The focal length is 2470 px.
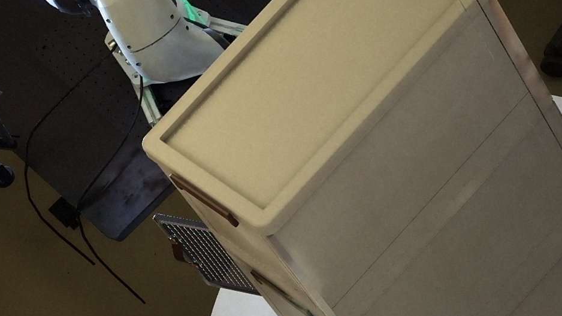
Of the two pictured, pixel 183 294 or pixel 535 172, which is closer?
pixel 535 172

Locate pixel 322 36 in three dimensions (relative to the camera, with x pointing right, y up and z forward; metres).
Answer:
(0.059, 0.173, 3.535)

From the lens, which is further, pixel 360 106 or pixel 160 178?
pixel 160 178

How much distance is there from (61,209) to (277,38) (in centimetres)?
211.8

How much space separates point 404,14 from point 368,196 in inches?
10.34

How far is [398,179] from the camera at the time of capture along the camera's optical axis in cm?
349.7

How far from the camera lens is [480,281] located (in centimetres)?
371.8

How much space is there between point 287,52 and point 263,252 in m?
0.292

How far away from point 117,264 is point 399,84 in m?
2.228

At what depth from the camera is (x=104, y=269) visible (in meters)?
5.555

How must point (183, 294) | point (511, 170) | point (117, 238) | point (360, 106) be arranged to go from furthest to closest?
point (183, 294)
point (117, 238)
point (511, 170)
point (360, 106)

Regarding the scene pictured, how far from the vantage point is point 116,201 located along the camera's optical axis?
4.396 metres

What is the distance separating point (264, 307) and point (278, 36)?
90.5 cm

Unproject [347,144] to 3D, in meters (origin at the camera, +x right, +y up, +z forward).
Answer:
(0.091, 0.018, 3.393)

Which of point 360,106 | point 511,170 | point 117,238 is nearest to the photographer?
point 360,106

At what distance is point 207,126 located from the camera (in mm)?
3528

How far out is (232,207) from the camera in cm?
340.5

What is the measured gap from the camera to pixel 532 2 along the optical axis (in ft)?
17.980

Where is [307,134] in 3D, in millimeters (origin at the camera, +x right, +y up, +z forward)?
(37, 33, 3440)

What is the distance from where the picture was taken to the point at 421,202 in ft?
11.654

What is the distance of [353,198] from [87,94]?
3.962 feet

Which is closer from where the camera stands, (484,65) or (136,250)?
(484,65)

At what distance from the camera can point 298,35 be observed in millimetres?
3556
